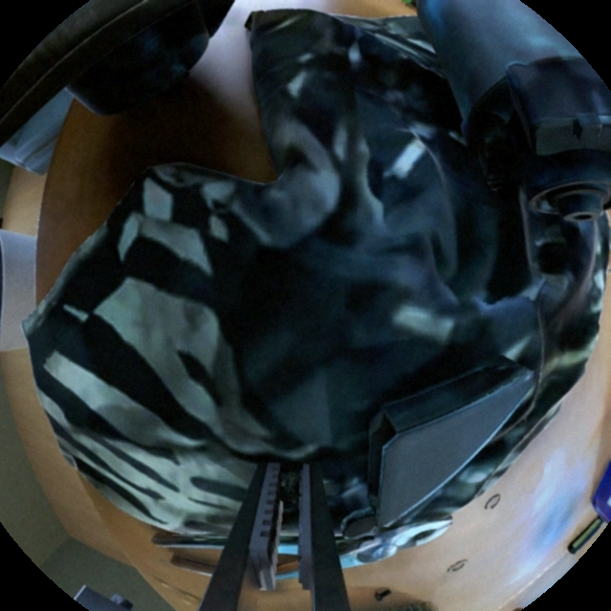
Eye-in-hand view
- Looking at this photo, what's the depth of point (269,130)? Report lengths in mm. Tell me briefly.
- It's 78 mm away.
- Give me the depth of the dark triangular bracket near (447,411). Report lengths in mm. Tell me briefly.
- The camera is 56 mm from the dark triangular bracket near (447,411).
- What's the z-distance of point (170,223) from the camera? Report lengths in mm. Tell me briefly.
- Somewhere near 77 mm.
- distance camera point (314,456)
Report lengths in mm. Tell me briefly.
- Maybe 77 mm.
